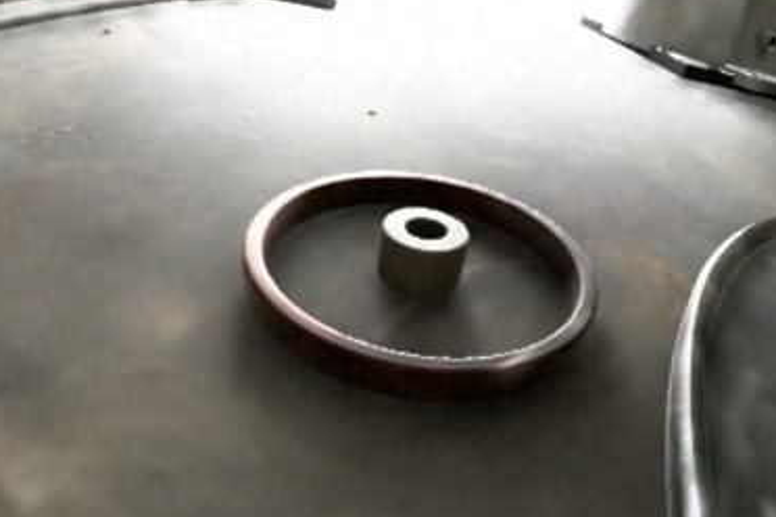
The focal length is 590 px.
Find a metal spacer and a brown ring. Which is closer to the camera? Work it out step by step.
Metal spacer: at (426, 272), depth ≈ 10.6 cm
Brown ring: at (393, 378), depth ≈ 8.5 cm
Comparison: 8.5 < 10.6
Closer to the camera: brown ring
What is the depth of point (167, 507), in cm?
6.8
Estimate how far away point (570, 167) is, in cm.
17.6
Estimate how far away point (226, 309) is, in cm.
10.3
